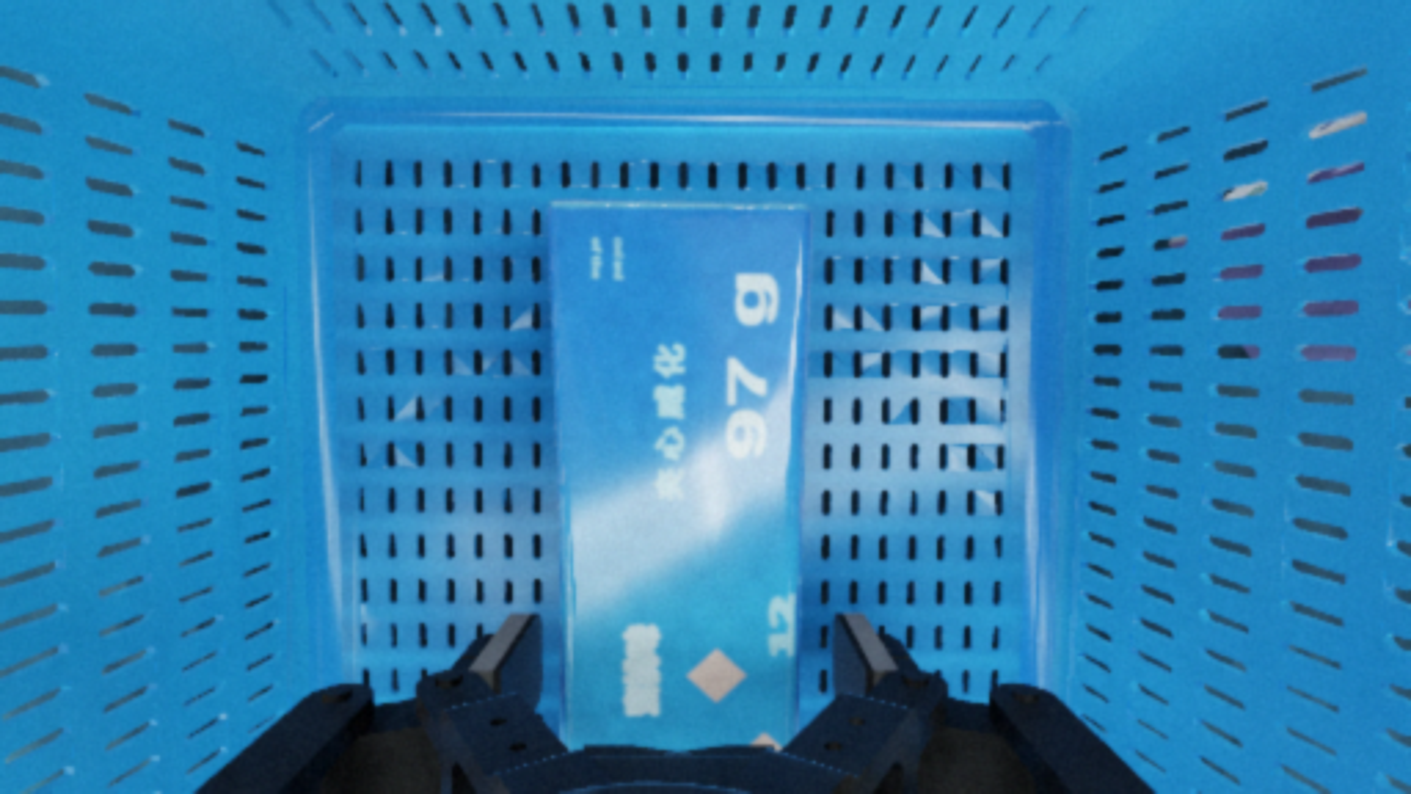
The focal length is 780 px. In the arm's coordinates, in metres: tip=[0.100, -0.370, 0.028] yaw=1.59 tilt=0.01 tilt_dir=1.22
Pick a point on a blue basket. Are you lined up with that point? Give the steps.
Blue basket: pixel (312, 464)
Where the gripper would land: (688, 631)
Gap right in the image ≈ -0.096 m
Gap up in the image ≈ 0.045 m
Image right, in the arm's axes = (cos(yaw), sin(yaw)) = (cos(1.59), sin(1.59)) = (-0.019, 1.000)
Image up, in the arm's axes = (-sin(yaw), cos(yaw)) = (-1.000, -0.019)
Move = gap right × image right + gap up × image up = -0.096 × (-0.019, 1.000) + 0.045 × (-1.000, -0.019) = (-0.043, -0.097) m
Goal = tip + move = (0.100, -0.370) + (-0.043, -0.097) = (0.057, -0.467) m
Distance to move = √((-0.043)² + (-0.097)²) = 0.106 m
Lined up (within 0.02 m)? 0.106 ≥ 0.02, so no
